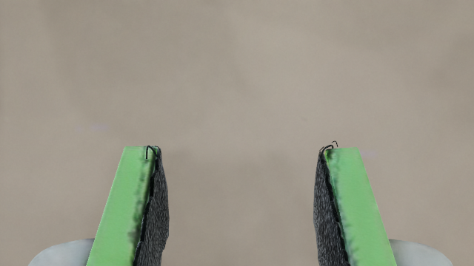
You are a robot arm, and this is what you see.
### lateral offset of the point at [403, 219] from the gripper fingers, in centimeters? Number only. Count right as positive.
7.6

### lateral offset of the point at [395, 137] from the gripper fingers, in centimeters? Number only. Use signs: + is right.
7.3

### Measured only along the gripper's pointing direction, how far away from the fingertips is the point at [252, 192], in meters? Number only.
0.081

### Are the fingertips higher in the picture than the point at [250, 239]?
yes

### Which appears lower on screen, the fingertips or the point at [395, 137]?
the fingertips

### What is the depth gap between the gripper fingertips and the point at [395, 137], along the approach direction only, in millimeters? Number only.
97

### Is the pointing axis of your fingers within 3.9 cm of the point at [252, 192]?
no

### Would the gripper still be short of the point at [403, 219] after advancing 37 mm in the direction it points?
yes

